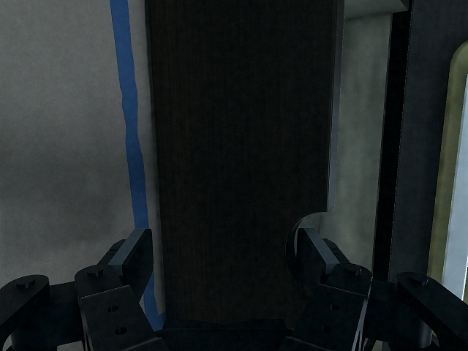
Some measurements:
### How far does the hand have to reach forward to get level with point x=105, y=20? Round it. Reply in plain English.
Point x=105, y=20 lies ahead of the gripper tips, along the gripper axis, by 4 cm.

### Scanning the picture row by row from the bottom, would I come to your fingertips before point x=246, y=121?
Yes.

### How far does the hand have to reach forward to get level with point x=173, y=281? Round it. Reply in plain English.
Point x=173, y=281 lies ahead of the gripper tips, along the gripper axis, by 4 cm.

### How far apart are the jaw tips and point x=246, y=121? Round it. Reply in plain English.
Measured from the fingertips, point x=246, y=121 is 6 cm away.

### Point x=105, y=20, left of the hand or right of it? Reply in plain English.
To bring the tool in line with point x=105, y=20, nudge it left.

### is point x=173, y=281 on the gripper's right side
No

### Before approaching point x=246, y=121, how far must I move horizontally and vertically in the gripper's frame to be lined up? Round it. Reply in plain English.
To line the gripper up with point x=246, y=121 in its own frame, it should move 1 cm to the right and 6 cm up.

